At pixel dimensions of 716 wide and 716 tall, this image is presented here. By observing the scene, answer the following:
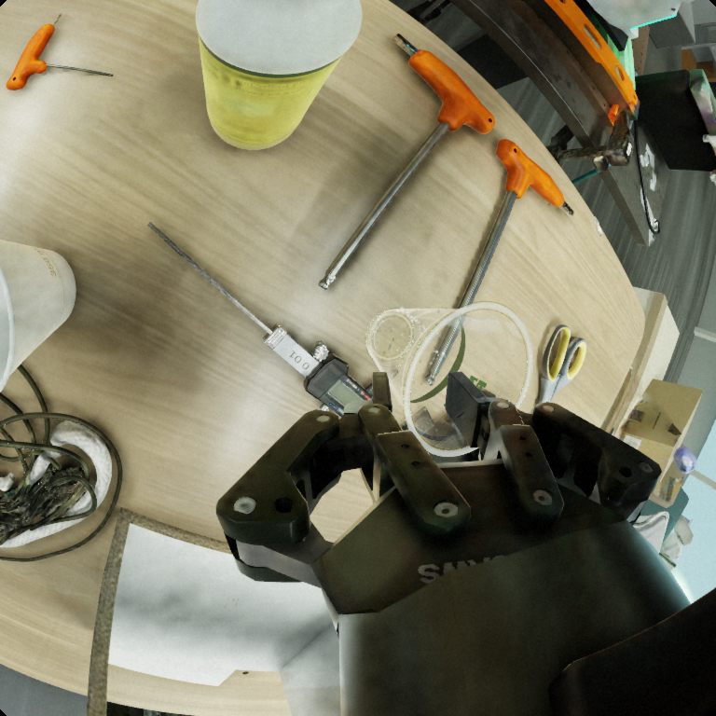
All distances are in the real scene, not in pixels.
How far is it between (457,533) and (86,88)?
1.083 ft

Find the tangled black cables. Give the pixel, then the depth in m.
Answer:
(35,491), 0.192 m

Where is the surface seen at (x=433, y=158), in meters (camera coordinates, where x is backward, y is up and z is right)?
(-0.251, 0.166, 0.063)

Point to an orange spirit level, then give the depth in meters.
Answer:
[602, 60], 0.194 meters

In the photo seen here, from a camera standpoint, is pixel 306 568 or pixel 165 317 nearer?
pixel 306 568

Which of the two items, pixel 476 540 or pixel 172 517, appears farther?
pixel 172 517

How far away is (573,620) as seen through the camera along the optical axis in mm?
27

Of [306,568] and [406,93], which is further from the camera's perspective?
[406,93]

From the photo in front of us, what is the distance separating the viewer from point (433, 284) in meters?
0.288

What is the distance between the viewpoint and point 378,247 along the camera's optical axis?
26.0cm

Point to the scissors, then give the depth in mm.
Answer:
[550,388], 373 mm

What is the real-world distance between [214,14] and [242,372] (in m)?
0.229

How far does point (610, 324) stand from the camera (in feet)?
1.348

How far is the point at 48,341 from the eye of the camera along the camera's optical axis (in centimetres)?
18.8

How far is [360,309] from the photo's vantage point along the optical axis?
27.2 centimetres

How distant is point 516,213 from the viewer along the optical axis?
296mm

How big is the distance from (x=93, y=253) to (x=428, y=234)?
0.261m

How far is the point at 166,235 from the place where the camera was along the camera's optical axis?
0.667ft

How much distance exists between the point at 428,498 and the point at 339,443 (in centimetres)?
4.8

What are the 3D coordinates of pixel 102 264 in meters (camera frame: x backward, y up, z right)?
(-0.191, 0.066, -0.181)
